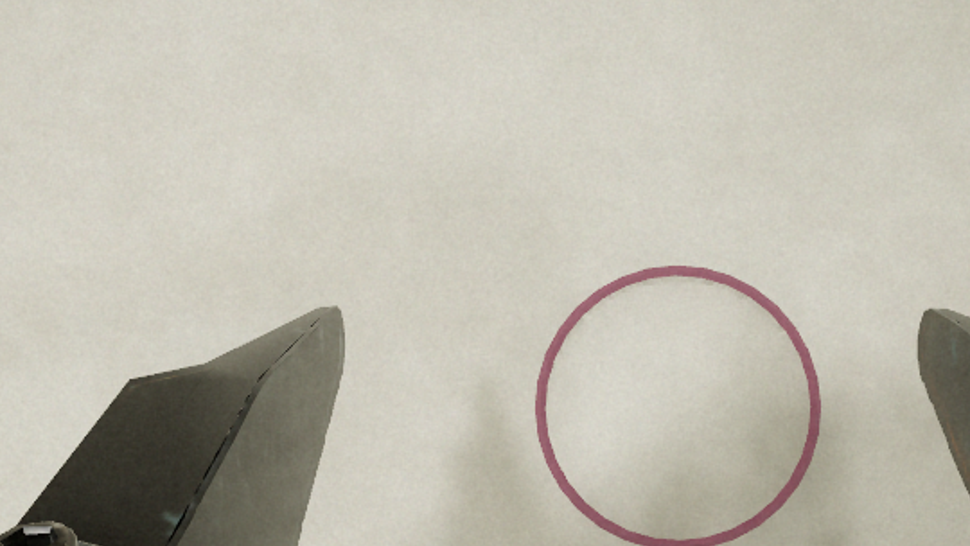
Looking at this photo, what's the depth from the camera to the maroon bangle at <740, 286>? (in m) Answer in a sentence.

I'd say 0.19 metres.

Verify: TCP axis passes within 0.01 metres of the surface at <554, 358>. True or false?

False.

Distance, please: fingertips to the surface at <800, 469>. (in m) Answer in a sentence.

That's about 0.07 metres.

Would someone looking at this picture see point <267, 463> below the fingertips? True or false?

True.

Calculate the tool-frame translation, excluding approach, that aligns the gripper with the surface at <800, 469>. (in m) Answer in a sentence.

Move the gripper 0.03 metres right and 0.04 metres down.

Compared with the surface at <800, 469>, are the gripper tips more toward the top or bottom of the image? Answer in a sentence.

The gripper tips are nearer the top of the image than the surface at <800, 469>.

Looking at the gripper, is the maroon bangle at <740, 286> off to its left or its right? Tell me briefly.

The maroon bangle at <740, 286>? right.

